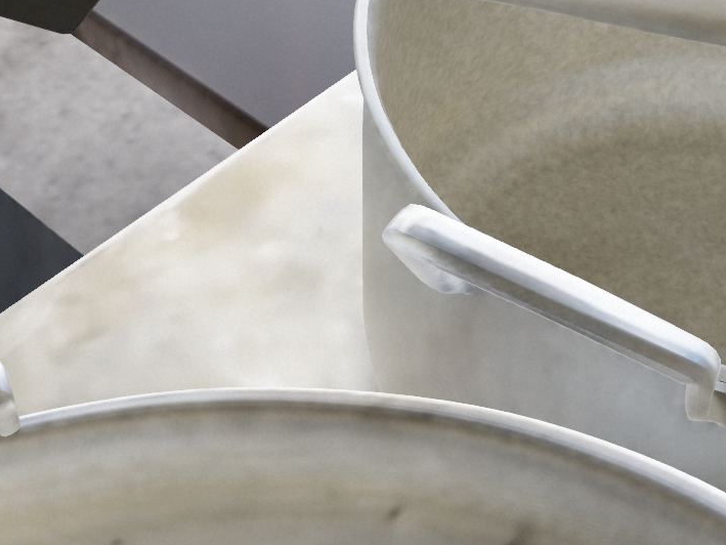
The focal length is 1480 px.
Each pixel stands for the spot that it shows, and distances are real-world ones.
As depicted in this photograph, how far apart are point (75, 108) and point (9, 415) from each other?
1693 mm

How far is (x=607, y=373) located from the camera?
366 millimetres

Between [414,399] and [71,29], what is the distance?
12.1 centimetres

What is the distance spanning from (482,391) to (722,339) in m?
0.16

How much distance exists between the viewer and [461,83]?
0.55 metres

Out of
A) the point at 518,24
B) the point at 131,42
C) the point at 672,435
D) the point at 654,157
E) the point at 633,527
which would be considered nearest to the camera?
the point at 633,527

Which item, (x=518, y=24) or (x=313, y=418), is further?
(x=518, y=24)

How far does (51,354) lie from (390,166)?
0.601 ft

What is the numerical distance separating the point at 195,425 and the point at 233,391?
11 millimetres

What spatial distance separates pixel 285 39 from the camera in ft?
3.02

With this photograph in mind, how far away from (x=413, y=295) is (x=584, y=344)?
68 mm

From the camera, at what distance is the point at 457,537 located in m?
0.31

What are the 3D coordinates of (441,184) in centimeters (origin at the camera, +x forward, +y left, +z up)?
(56.8, -3.0, 3.4)

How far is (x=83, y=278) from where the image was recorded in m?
0.56

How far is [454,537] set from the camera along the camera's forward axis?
0.31m

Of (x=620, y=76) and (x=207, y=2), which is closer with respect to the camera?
(x=620, y=76)

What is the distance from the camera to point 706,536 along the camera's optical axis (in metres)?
0.28

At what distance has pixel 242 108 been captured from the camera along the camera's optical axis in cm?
88.0

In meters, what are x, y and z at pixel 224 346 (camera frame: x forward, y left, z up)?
(0.534, 0.050, -0.027)

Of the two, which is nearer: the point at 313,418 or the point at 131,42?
the point at 313,418

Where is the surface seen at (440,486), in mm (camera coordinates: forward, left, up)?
(312, -16, -45)

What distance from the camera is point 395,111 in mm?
508

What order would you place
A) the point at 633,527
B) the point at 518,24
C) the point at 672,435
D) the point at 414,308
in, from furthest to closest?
1. the point at 518,24
2. the point at 414,308
3. the point at 672,435
4. the point at 633,527
